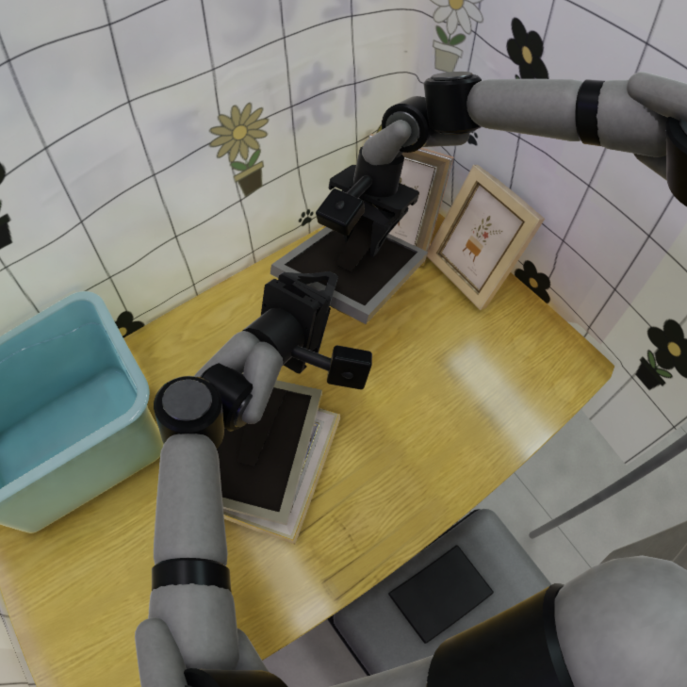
- Depth reading at the spot at (256, 351) in centimeters? Number only.
= 52.9
- Need depth of the spot at (467, 401) from the camera. [centimeters] Number only.
= 76.7
- Tell me the distance from the viewpoint to the blue plastic storage tub at (21, 436). [centimeters] Number only.
= 70.3
- How far does the spot at (510, 568) lie from the point of view of this shot in centimeters? Number only.
= 112.8
- The spot at (194, 328) is how far from the camera in centimeters? Number only.
= 82.0
- Compute the depth of the spot at (253, 436) in camera coordinates. [centimeters] Number only.
= 69.1
